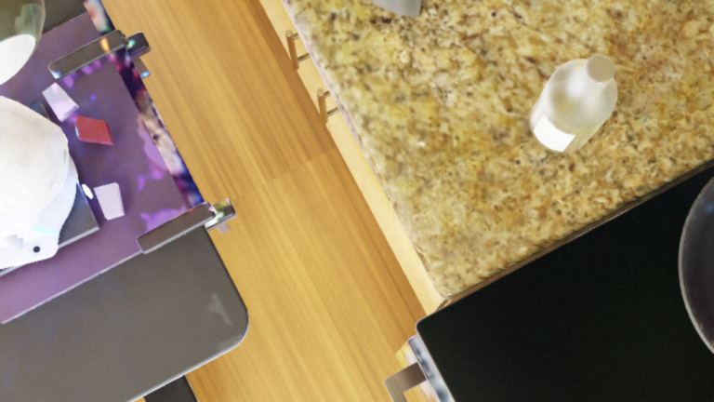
**Question:** Need depth of the translucent bottle located at 558,127 from the camera. Reply in plain English.
**Answer:** Looks like 5.0 ft.

**Question:** At what distance from the camera does point 167,100 appear? Reply in plain English.
**Answer:** It's 8.4 ft away.

**Question:** What's the depth to point 383,127? Reply in plain English.
**Answer:** Looks like 5.4 ft.

**Question:** is point 390,211 more distant from the lens than point 243,122
**Answer:** No

**Question:** Which one is less deep in the scene, point 387,106 or point 367,233? Reply in plain English.
**Answer:** Point 387,106 is the nearer one.

**Question:** At what distance from the camera does point 399,130 appear? Reply in plain English.
**Answer:** Somewhere near 5.4 ft.

**Question:** Could you tell me how far apart the translucent bottle located at 558,127 and point 390,211 really are? Reply in plain English.
**Answer:** Best guess: 1.9 ft.

**Question:** Using depth, how far is point 367,233 from point 387,106? Reply in plain English.
**Answer:** Around 2.9 ft.

